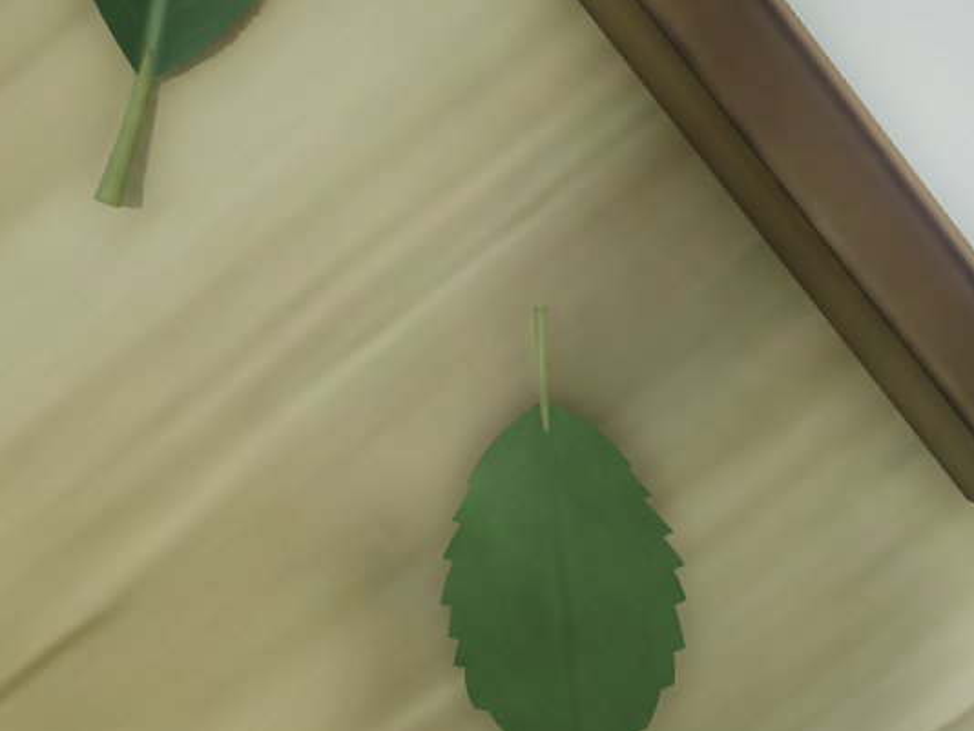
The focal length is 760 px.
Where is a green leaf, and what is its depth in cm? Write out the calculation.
Position in the image: (537, 549)
Endpoints: (456, 513), (685, 601)
Size in the image = √((685 − 456)² + (601 − 513)²) = 245 px
Real size ≈ 4.4 cm
Distance from the camera = focal length × real size ÷ size in the image = 760 × 4.4 ÷ 245 = 13.6 cm
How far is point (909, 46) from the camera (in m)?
0.107
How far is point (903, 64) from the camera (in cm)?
10.7
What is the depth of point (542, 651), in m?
0.134
